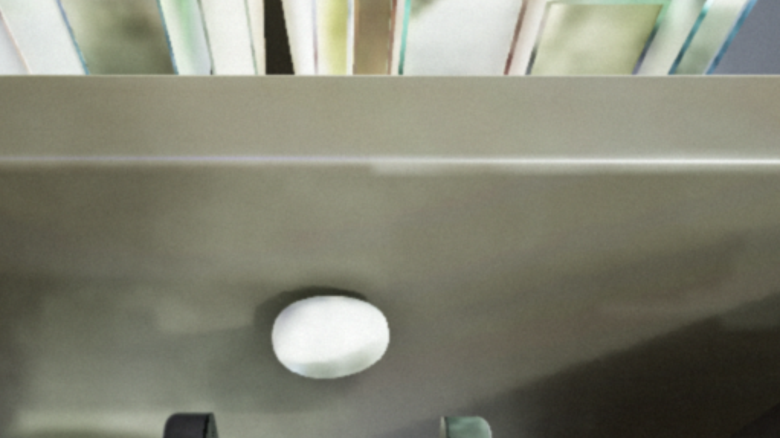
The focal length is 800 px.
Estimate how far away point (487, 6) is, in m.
0.197
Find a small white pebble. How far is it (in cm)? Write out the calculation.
Position in the image: (324, 324)
Opposite edges: (271, 337), (389, 337)
Size in pixels = 389 − 271 = 118 px
True size ≈ 2.1 cm
Distance from the camera = focal length × true size ÷ size in pixels = 800 × 2.1 ÷ 118 = 14.2 cm
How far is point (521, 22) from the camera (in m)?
0.200
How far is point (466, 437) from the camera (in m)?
0.115
